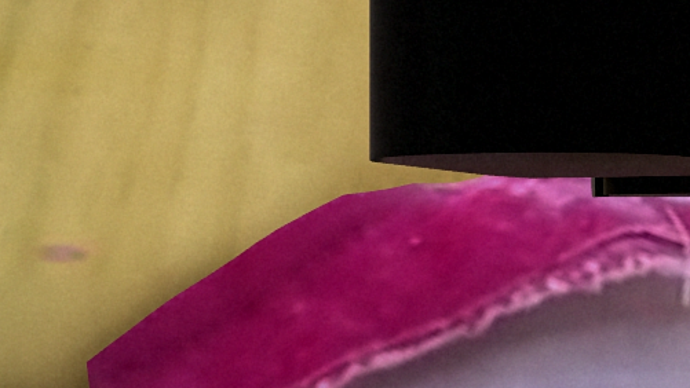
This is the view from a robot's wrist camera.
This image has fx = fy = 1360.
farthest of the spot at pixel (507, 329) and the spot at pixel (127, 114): The spot at pixel (127, 114)
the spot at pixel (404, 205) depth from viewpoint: 181 millimeters
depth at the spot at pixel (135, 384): 157 millimeters
